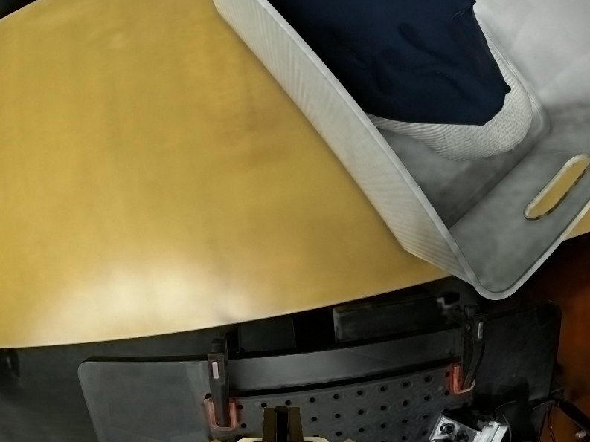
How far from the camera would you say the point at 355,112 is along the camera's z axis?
0.674 feet

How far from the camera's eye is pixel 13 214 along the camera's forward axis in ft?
1.142

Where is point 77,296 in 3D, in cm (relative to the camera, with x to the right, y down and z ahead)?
(-24.7, 8.6, 35.6)

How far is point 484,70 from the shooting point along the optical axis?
0.243 metres

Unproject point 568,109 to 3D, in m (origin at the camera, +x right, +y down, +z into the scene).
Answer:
(0.332, -0.133, 0.338)

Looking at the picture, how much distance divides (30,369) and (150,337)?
597 millimetres

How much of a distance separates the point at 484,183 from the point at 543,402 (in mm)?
313

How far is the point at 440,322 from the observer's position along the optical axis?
38.1 centimetres

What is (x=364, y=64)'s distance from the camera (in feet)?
0.857

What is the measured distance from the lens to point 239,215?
1.193 feet

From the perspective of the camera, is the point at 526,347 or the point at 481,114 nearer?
the point at 481,114

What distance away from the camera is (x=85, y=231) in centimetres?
35.5

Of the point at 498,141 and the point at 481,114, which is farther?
the point at 498,141

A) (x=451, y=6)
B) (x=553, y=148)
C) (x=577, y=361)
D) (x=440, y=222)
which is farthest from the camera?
(x=577, y=361)

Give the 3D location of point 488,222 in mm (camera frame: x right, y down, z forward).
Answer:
(188, 1, 318)

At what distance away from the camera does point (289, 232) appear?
36.7 centimetres

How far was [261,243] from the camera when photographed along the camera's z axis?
366 millimetres

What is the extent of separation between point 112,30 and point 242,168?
9.25 inches

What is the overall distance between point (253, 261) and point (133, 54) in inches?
10.55

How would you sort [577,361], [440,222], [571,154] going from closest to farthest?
1. [440,222]
2. [571,154]
3. [577,361]

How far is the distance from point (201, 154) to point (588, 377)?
79.2 centimetres

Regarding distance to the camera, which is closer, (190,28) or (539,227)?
(539,227)

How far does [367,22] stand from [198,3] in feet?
0.686
